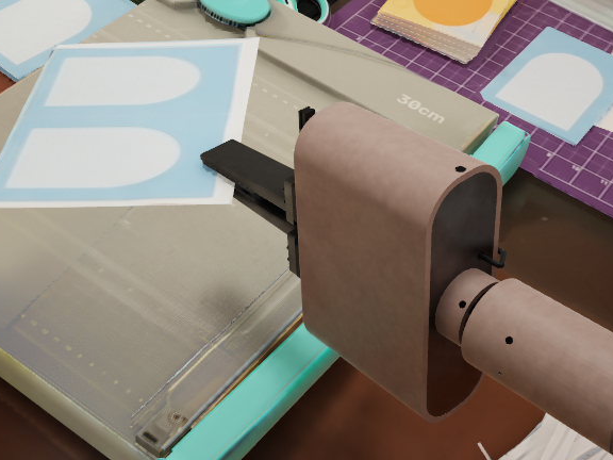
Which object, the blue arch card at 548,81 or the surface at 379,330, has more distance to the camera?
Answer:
The blue arch card at 548,81
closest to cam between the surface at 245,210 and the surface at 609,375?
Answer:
The surface at 609,375
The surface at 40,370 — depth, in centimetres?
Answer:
66.1 cm
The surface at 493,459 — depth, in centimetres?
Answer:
69.7 cm
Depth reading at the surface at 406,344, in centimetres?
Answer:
54.5 cm
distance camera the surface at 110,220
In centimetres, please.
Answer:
75.1 cm
